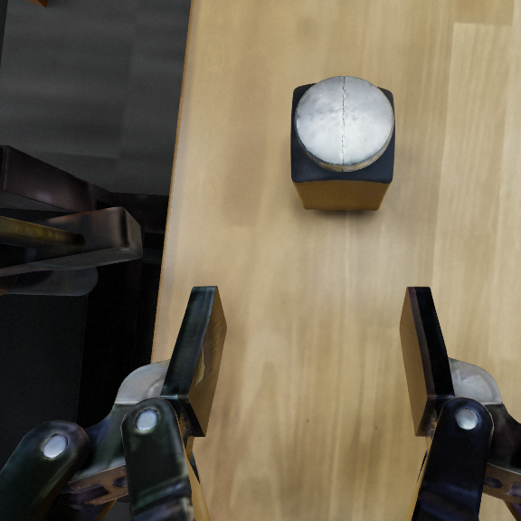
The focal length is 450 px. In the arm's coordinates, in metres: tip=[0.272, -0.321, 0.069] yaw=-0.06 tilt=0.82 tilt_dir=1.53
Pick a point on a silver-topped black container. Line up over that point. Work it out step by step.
Silver-topped black container: at (324, 146)
Where the gripper would land: (317, 292)
Gap right in the picture ≈ 0.004 m
Gap up in the picture ≈ 0.046 m
Picture right, in the arm's axes = (cos(yaw), sin(yaw)) = (cos(-0.06), sin(-0.06)) = (0.998, -0.060)
Picture up, in the arm's axes = (-sin(yaw), cos(yaw)) = (0.060, 0.998)
Move = gap right × picture right + gap up × picture up = 0.004 × (0.998, -0.060) + 0.046 × (0.060, 0.998) = (0.007, 0.046) m
Target = tip + move = (0.272, -0.321) + (0.007, 0.046) = (0.279, -0.275) m
Length of the move = √(0.007² + 0.046²) = 0.047 m
Lined up before moving (within 0.02 m)? 0.047 ≥ 0.02, so no
